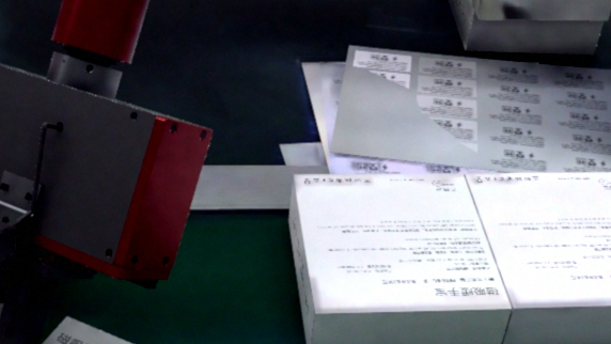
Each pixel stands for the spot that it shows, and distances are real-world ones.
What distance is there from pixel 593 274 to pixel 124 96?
0.40 meters

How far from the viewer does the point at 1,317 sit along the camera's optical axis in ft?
1.78

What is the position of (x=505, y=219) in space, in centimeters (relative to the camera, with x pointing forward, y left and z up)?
(68.6, -13.4, -3.2)

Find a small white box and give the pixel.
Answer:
[365, 275]

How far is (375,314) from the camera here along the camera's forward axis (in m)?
0.61

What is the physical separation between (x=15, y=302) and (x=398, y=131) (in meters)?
0.37

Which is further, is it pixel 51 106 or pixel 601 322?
pixel 601 322

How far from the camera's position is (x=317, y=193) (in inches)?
27.21

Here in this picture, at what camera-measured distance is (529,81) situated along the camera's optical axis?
0.90 meters

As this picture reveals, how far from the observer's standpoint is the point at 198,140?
529mm

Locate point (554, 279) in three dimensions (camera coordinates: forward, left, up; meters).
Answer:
(0.645, -0.157, -0.067)

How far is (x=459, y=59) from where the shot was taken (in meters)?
0.92

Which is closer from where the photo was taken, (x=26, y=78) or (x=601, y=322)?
(x=26, y=78)

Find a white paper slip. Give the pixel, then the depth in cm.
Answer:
[471, 67], 90.7 cm

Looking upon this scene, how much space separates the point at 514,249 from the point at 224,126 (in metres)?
0.27

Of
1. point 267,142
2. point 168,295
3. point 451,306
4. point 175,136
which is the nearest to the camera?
point 175,136

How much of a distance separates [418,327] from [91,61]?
0.25 metres

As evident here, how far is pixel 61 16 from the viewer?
1.770ft

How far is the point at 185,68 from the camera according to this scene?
879 millimetres
